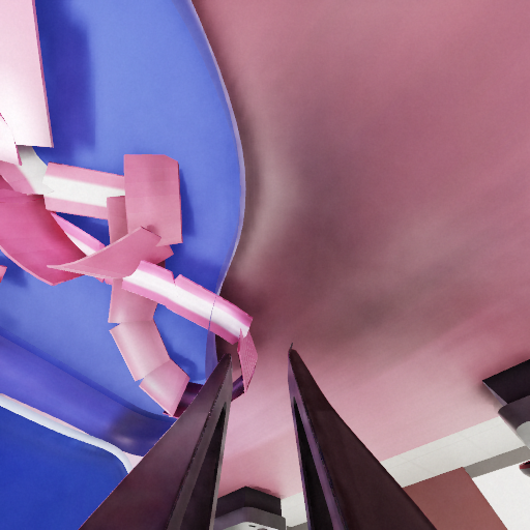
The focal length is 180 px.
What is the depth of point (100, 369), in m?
0.130
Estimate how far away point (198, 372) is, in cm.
13.2
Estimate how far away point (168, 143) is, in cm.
7.3
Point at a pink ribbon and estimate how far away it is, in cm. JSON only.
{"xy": [42, 249], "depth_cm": 7.3}
